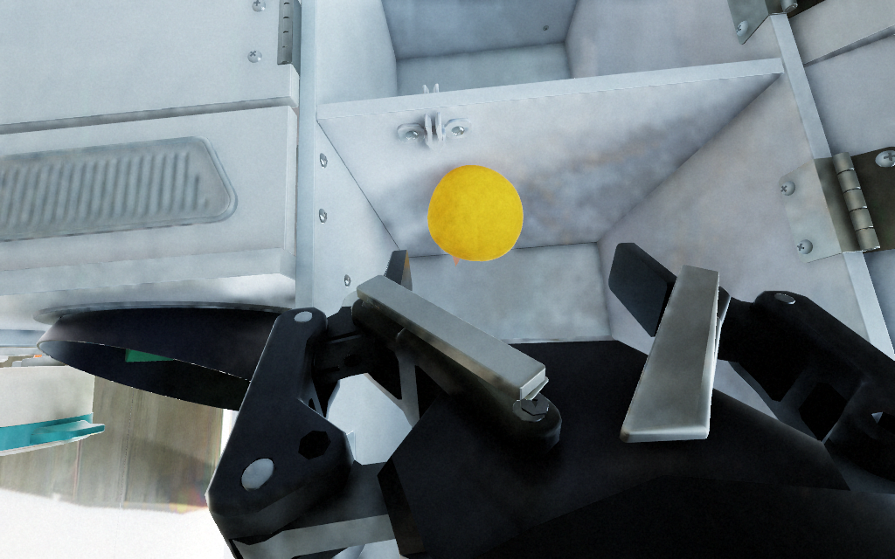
> What lateral correction lines the TCP up with the spot at pixel <322, 251>? Give it in inches.
About 3.5 in left, I think.
> What lateral correction lines the TCP up with the yellow ball toy at <468, 195>? Give it in inches.
About 0.5 in left, I think.
> What lateral correction lines the TCP up with the spot at pixel <846, 148>? Give it in inches.
About 6.4 in right, I think.
> What lateral correction lines the TCP up with the spot at pixel <419, 4>? Give it in inches.
About 1.9 in left, I think.
> In the gripper's camera frame: up or down to point at the spot at pixel <322, 251>?
Move the hand down.
> Where is the yellow ball toy at <468, 195> vertically relative to where my hand is pointing, in the wrist camera image? Give it in inches.
Around 0.1 in up, I think.
> Along the gripper's forward direction, how far do the fingertips have left to the yellow ball toy at <468, 195>? Give it in inches.
Estimated 2.8 in.
> How far forward of the tool tip is the spot at pixel <322, 251>, along the tool axis? Give it in inches.
I'd say 0.9 in.
